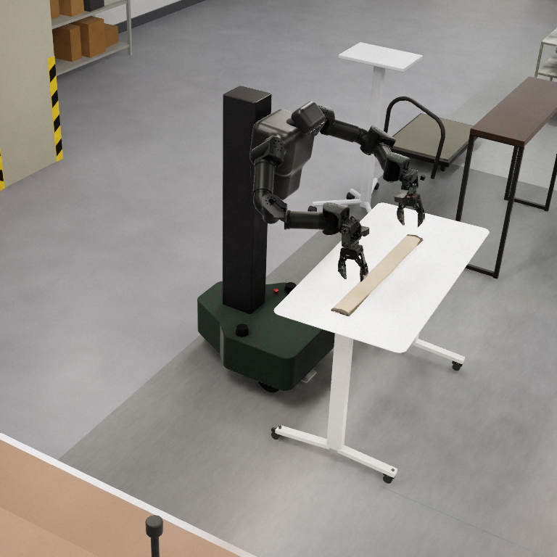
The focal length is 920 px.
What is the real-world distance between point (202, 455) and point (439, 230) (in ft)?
5.167

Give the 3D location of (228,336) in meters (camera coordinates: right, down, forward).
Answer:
(-0.244, 0.286, 4.523)

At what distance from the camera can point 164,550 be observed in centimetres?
375.4

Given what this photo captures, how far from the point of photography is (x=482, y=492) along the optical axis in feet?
13.544

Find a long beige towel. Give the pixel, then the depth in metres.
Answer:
(351, 300), 3.946 metres

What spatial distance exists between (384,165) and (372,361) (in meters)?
1.178

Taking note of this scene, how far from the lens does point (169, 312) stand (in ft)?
17.166

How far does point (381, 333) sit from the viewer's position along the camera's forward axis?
376.5 cm

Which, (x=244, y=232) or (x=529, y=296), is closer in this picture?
(x=244, y=232)

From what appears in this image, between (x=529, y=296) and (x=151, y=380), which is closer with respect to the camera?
(x=151, y=380)

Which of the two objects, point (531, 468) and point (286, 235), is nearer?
point (531, 468)

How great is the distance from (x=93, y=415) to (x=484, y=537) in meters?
1.897

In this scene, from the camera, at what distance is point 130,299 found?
5328mm

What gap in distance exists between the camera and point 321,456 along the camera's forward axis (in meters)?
4.276

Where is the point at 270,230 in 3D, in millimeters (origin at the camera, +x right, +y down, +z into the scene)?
(-50, -314, 6104)

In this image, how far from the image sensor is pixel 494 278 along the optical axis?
18.769 ft

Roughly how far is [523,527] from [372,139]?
6.174 feet

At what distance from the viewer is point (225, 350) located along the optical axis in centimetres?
457.9
